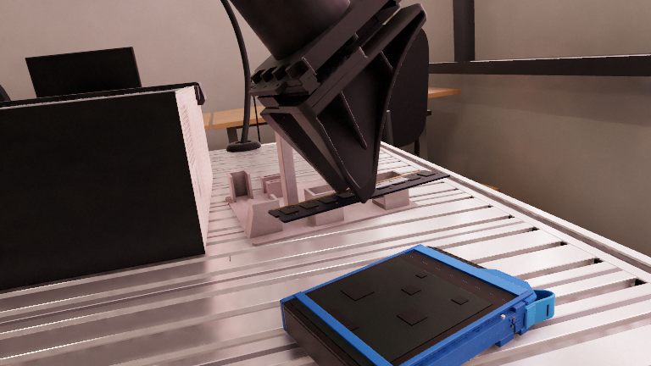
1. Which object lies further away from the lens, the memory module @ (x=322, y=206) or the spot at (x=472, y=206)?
The spot at (x=472, y=206)
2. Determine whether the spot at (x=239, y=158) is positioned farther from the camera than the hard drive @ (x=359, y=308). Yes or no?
Yes
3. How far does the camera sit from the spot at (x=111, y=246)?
43.9 cm
